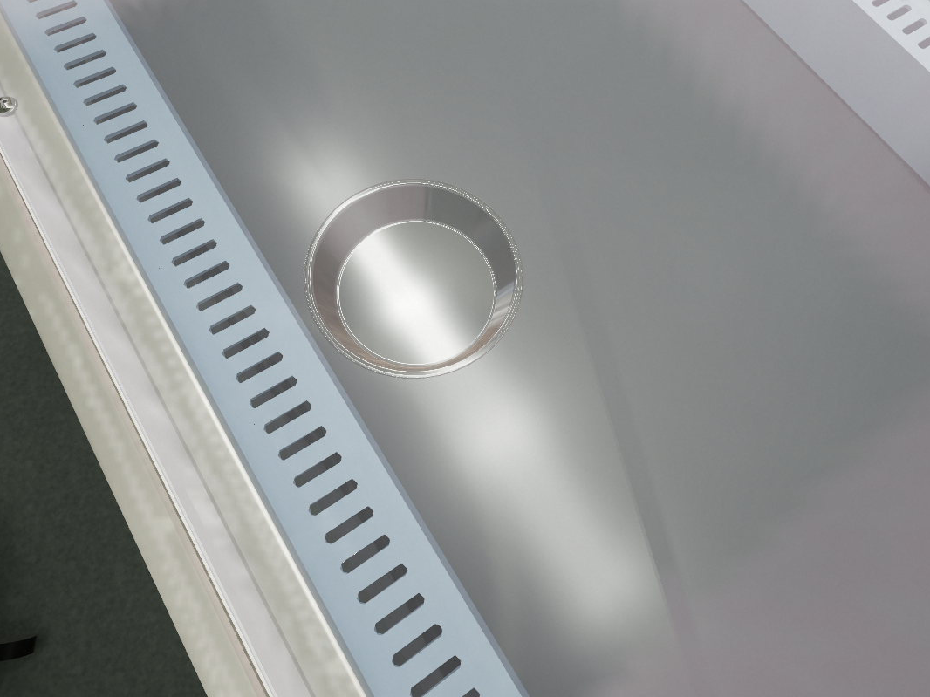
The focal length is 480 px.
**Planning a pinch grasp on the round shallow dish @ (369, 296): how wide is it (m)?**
Looks like 0.075 meters.

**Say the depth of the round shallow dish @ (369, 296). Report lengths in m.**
The round shallow dish @ (369, 296) sits about 0.181 meters away.

